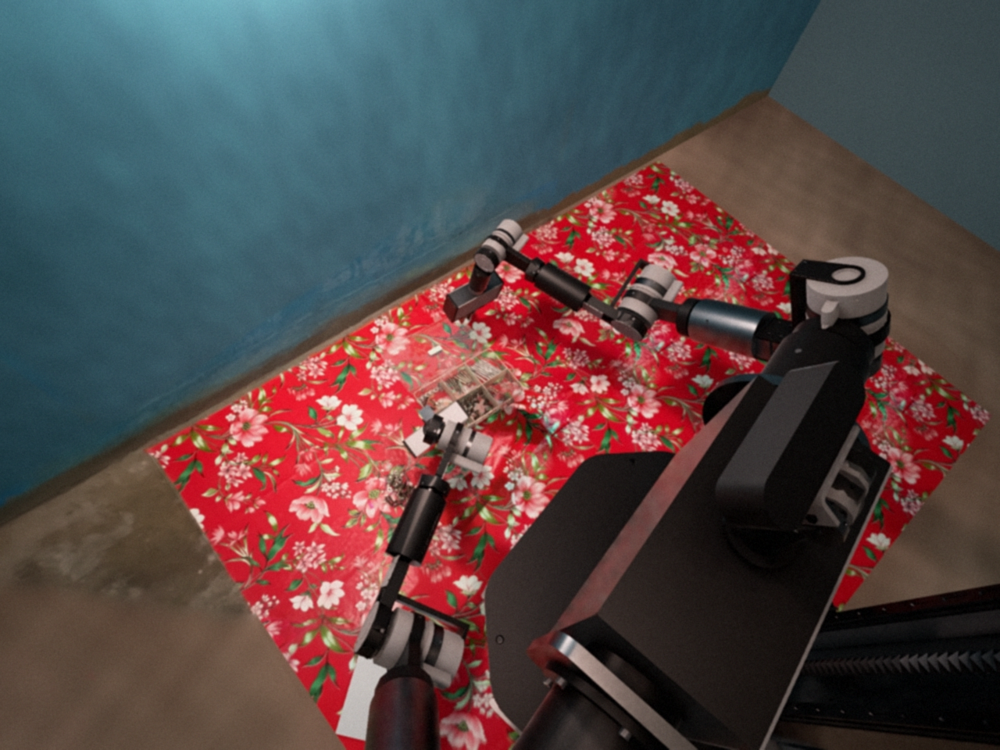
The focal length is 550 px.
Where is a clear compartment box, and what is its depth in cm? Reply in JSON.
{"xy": [425, 352], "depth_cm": 141.6}
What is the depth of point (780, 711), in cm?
45.5
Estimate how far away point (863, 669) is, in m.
0.559
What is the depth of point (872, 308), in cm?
74.6
